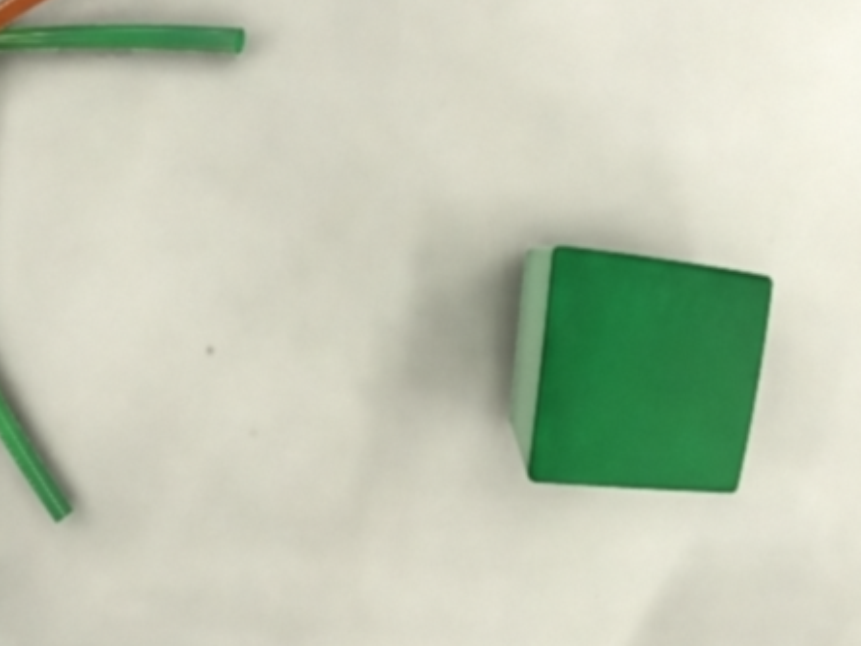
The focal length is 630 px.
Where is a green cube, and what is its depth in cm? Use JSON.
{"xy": [609, 410], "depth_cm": 12.8}
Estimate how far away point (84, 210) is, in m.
0.16
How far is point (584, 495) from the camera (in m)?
0.18
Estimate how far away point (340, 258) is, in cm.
16.8
